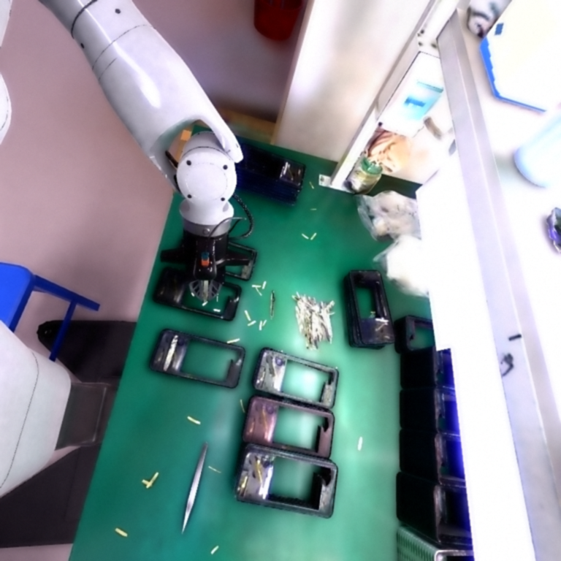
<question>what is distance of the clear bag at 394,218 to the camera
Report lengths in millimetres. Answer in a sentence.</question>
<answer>The estimated depth of the clear bag at 394,218 from the camera is 798 millimetres.</answer>
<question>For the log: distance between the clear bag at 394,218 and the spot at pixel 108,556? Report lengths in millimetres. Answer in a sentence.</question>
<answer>Measured in 3D, the distance from the clear bag at 394,218 to the spot at pixel 108,556 is 871 millimetres.</answer>
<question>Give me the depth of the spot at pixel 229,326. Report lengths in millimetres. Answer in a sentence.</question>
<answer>The depth of the spot at pixel 229,326 is 624 millimetres.</answer>
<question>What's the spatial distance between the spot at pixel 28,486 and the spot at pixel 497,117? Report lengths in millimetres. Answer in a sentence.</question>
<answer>The spot at pixel 497,117 lies at a distance from the spot at pixel 28,486 of about 1516 millimetres.</answer>
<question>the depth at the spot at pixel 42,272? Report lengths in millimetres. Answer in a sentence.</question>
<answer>The depth of the spot at pixel 42,272 is 1278 millimetres.</answer>
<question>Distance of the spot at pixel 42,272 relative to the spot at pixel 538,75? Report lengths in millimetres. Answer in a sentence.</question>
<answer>The distance of the spot at pixel 538,75 from the spot at pixel 42,272 is about 1609 millimetres.</answer>
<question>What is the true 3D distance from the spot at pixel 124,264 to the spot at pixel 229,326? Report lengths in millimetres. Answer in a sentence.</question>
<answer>The Euclidean distance from the spot at pixel 124,264 to the spot at pixel 229,326 measures 971 millimetres.</answer>
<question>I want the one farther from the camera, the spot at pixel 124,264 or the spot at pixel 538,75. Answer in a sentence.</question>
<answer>Comparing how far the spot at pixel 124,264 and the spot at pixel 538,75 are from the camera, the farther is the spot at pixel 124,264.</answer>
